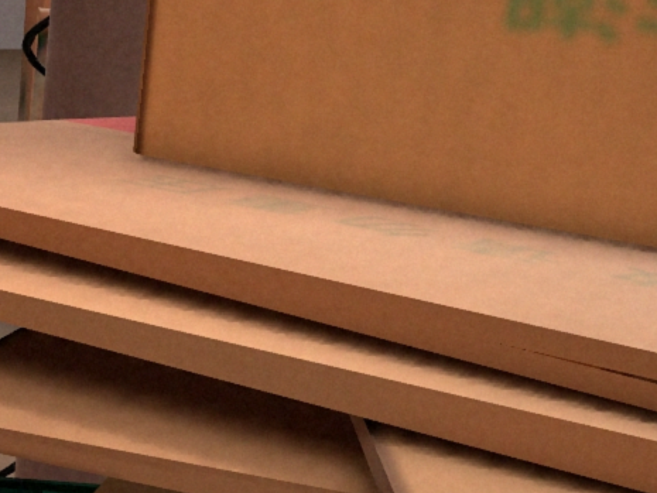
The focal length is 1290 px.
Camera distance of the spot at (x=168, y=353)? (Unit: metres) Digits only.

0.167

Camera distance of the spot at (x=409, y=117)? (Unit: metres) Digits only.

0.239

Camera distance of the spot at (x=24, y=373)? (Unit: metres) Digits only.

0.190

